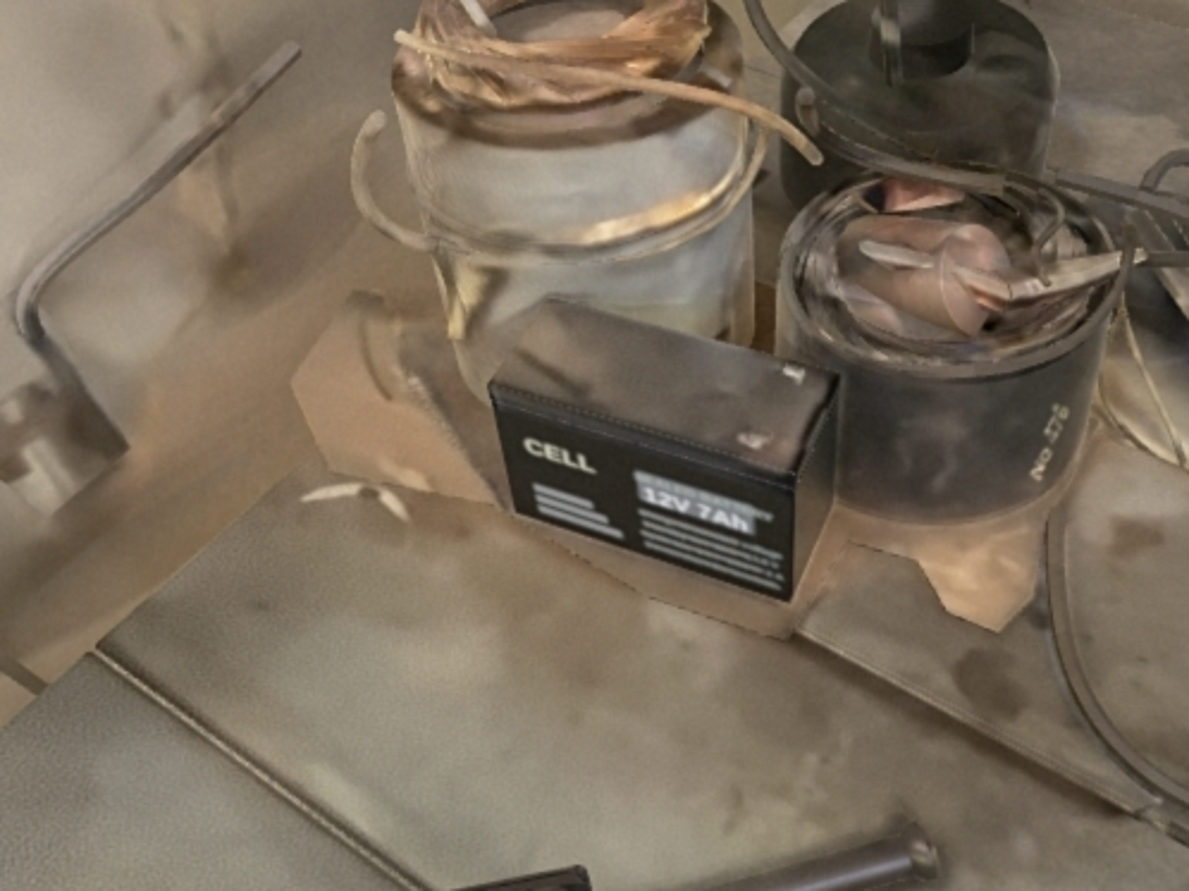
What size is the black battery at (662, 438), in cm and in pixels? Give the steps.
True span: about 17.0 cm
Edge pixels: (489, 381), (835, 495)
Span in the image = sqrt((835 - 489)^2 + (495 - 381)^2) = 364 px
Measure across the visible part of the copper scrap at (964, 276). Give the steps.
True span: about 5.3 cm
Edge pixels: (945, 329), (983, 227)
Span in the image = sqrt((983 - 945)^2 + (329 - 227)^2) = 109 px
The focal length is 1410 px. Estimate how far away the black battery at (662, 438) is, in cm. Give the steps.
Distance from the camera = focal length * true span / span in the image = 1410 * 17.0 / 364 = 65.9 cm
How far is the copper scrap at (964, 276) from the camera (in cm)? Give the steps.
Distance from the camera = focal length * true span / span in the image = 1410 * 5.3 / 109 = 68.6 cm
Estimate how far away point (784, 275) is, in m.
0.636
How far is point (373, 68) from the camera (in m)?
1.478
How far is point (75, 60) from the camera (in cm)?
118.1
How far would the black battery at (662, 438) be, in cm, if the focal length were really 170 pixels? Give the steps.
Distance from the camera = focal length * true span / span in the image = 170 * 17.0 / 364 = 7.9 cm
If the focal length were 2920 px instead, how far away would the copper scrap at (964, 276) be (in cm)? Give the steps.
Distance from the camera = focal length * true span / span in the image = 2920 * 5.3 / 109 = 142.0 cm
